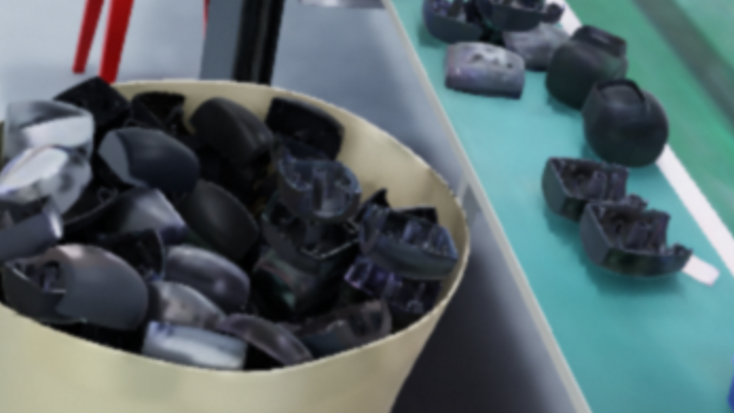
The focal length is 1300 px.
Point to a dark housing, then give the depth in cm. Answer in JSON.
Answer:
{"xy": [500, 77], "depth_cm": 198.9}

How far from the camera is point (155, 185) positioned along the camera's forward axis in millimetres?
1795

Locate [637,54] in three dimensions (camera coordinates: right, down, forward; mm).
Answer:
(464, -261, 2231)

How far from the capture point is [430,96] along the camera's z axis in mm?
2001

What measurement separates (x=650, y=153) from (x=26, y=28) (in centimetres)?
193.8

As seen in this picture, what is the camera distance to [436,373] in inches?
98.80

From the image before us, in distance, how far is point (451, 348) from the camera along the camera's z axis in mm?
2578

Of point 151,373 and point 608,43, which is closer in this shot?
point 151,373

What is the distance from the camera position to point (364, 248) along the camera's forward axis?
1.721m

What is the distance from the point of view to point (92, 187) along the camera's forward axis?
1.812 metres

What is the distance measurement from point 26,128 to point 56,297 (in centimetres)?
36.4

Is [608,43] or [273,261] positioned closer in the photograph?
[273,261]

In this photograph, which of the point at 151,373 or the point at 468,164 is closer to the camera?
the point at 151,373

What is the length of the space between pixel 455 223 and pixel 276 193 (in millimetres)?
271

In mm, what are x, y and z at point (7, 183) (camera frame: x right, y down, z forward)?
(-474, -31, 1698)

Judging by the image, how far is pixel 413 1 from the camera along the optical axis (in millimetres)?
2232

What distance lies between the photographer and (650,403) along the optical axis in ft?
4.900

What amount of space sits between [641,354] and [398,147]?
1.945 ft
